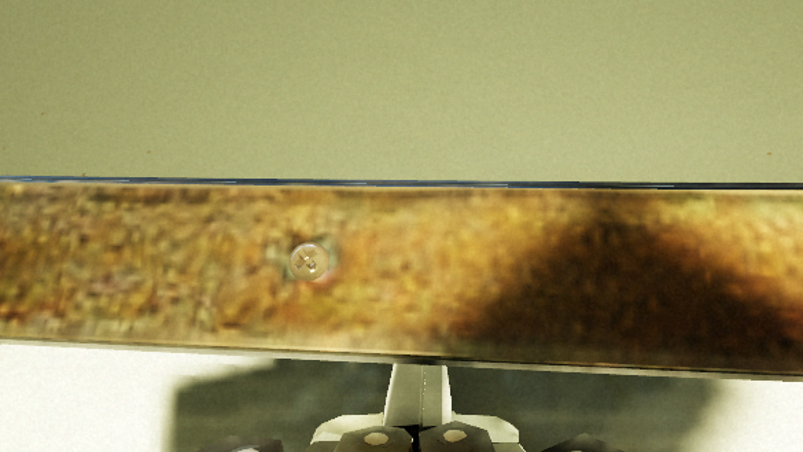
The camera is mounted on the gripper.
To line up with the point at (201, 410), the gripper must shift left.
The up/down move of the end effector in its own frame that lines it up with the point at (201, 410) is 0.020 meters down.
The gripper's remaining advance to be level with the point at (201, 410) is 0.030 meters.
